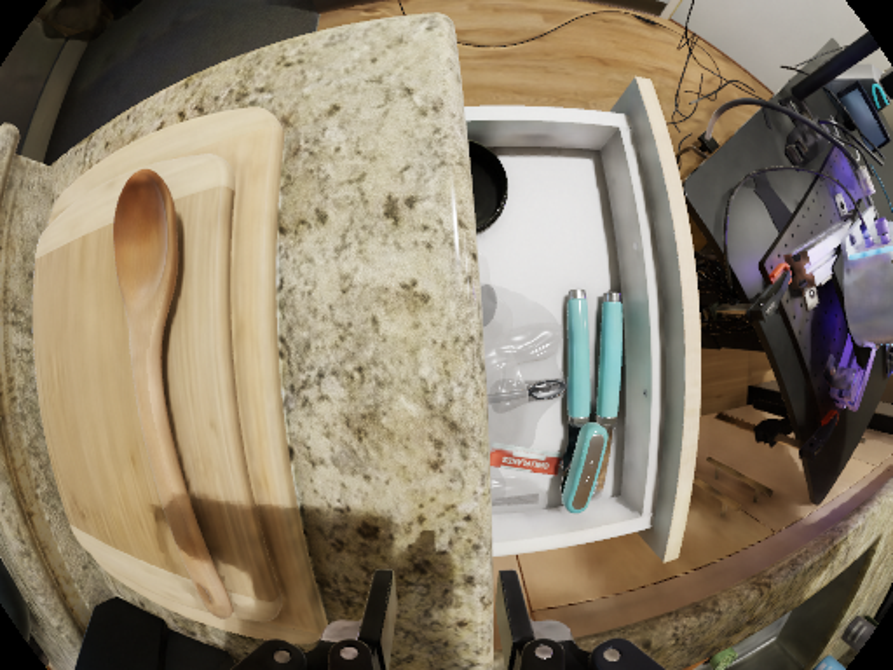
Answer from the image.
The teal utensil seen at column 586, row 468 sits 289 mm from the camera.
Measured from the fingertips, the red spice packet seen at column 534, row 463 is 237 mm away.
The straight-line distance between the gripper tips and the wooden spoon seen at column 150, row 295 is 218 mm.
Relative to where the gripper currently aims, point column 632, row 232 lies 172 mm right and 181 mm up.
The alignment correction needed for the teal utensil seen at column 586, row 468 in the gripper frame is 126 mm right and 33 mm down.
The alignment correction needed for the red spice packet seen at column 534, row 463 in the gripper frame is 87 mm right and 42 mm down.
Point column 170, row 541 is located 234 mm from the end effector's fingertips.
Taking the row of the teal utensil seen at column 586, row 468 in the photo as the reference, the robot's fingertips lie below it.
